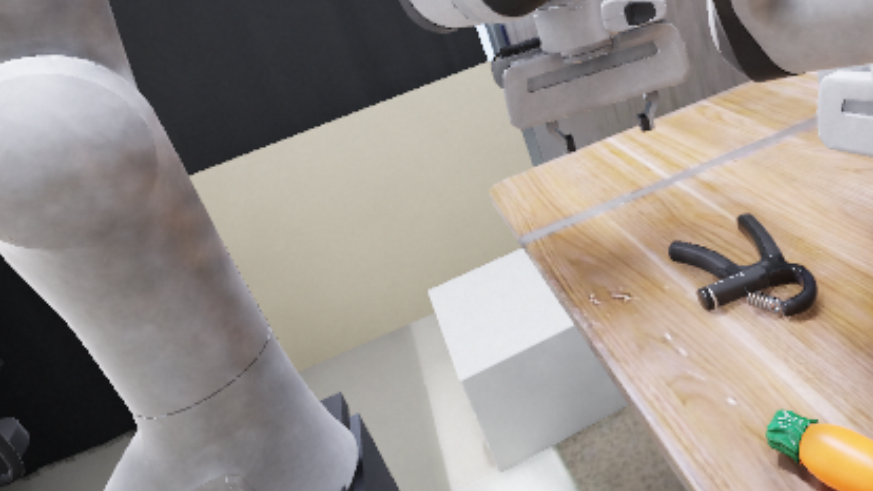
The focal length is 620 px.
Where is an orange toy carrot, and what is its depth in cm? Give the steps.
Location: (867, 481)
Edges: (838, 490), (865, 436)
Apparent size = √((865 − 838)² + (490 − 436)²) = 60 px
True size ≈ 3.7 cm
Depth = focal length × true size ÷ apparent size = 620 × 3.7 ÷ 60 = 38.2 cm
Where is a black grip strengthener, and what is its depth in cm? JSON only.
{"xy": [762, 275], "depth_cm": 57.2}
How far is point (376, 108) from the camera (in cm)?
204.7
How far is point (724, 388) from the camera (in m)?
0.49
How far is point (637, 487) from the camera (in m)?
1.42
